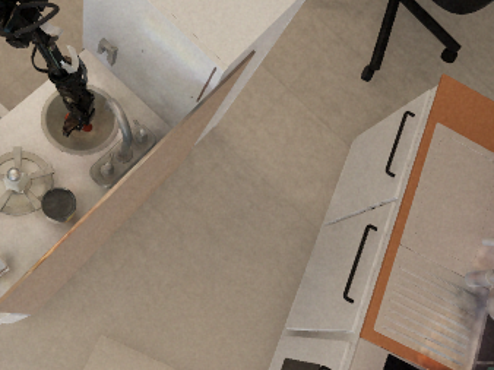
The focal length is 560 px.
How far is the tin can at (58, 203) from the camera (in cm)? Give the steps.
Actual span ≈ 7.1 cm
Edge pixels: (58, 187), (58, 223)
Span in the image = 223 − 187 = 36 px
Depth = focal length × actual span / span in the image = 560 × 7.1 / 36 = 110.4 cm
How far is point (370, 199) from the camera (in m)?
1.502
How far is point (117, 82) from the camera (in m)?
1.237
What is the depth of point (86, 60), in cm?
123.2
